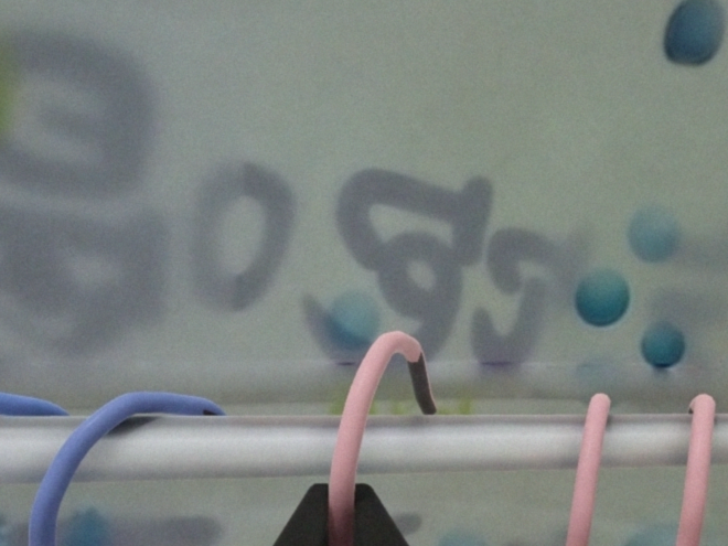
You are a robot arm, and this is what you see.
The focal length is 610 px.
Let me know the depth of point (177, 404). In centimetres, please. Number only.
11.7
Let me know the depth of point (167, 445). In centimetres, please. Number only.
10.8
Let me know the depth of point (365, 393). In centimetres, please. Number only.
10.2
